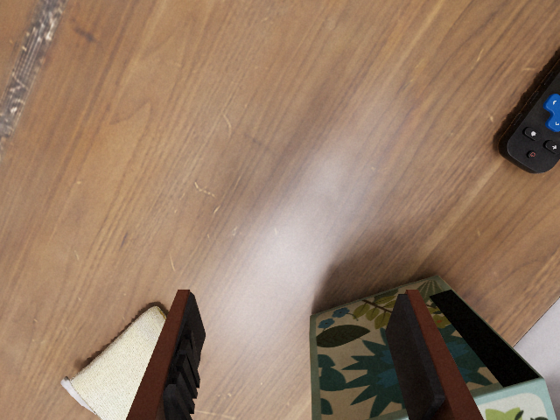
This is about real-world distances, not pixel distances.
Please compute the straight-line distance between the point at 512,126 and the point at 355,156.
11.0 cm
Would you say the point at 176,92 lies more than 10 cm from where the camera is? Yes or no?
Yes
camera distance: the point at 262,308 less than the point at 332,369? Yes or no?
No
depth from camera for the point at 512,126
23.4 cm
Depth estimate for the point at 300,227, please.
27.5 cm
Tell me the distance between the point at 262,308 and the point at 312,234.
8.2 cm
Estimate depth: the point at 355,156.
26.1 cm
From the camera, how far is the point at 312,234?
27.6 cm
